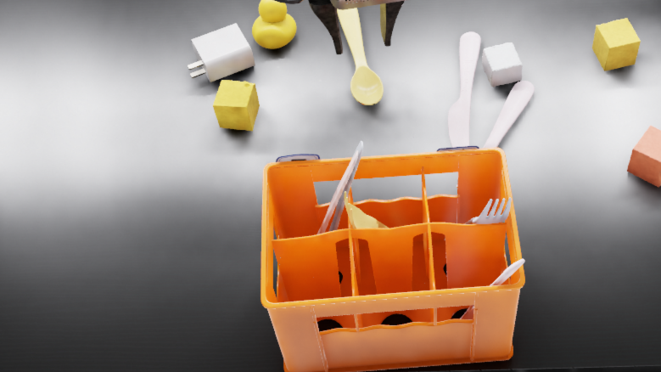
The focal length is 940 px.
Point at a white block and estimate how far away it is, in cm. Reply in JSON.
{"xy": [495, 60], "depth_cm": 95.9}
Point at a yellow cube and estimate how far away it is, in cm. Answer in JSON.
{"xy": [610, 47], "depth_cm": 95.6}
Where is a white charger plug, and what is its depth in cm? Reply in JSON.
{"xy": [230, 47], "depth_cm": 96.5}
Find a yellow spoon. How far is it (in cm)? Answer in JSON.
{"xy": [349, 19], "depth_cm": 101.8}
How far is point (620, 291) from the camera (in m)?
0.842
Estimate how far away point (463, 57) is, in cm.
98.9
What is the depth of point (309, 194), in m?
0.795
